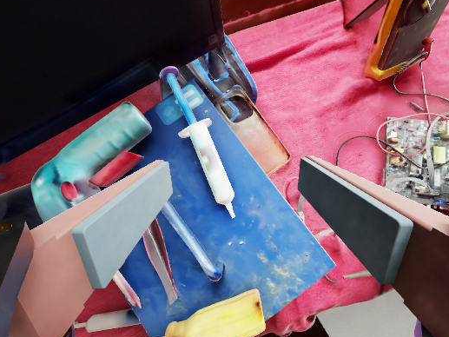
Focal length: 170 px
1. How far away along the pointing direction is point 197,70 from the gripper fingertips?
roughly 24.5 cm
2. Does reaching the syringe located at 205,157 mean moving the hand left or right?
left
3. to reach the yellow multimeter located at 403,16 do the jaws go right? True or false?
true
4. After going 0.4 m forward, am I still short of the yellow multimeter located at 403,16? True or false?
false
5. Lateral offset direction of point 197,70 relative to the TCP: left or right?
left
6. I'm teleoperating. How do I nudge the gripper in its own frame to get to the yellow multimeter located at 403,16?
right 23.8 cm, up 16.2 cm and forward 19.1 cm
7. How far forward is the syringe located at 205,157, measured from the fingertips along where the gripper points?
roughly 5.3 cm
